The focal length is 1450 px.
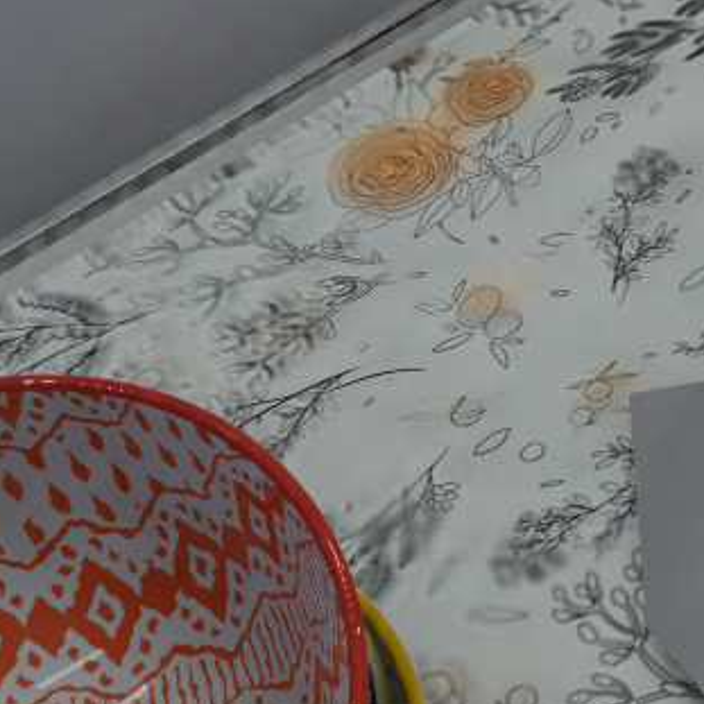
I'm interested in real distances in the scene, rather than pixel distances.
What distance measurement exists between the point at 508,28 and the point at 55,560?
0.276 meters

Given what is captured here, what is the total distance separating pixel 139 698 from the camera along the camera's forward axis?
258 millimetres

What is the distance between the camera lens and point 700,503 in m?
0.334

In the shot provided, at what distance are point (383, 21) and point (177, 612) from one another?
309 millimetres

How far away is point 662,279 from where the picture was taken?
0.387 meters

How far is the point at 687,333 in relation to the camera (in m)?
0.372

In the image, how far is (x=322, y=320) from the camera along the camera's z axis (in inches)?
16.15

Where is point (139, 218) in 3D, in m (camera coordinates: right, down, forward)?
(-0.064, -0.040, 0.459)

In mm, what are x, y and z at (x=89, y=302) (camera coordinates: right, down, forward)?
(-76, -14, 440)

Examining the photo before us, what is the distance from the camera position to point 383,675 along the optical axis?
0.751 feet

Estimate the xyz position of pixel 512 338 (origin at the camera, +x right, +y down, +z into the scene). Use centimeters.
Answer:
(4.3, -0.4, 38.7)

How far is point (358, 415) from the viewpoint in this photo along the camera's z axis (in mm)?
384

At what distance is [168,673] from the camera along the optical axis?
25.6 centimetres

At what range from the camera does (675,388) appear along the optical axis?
14.16 inches
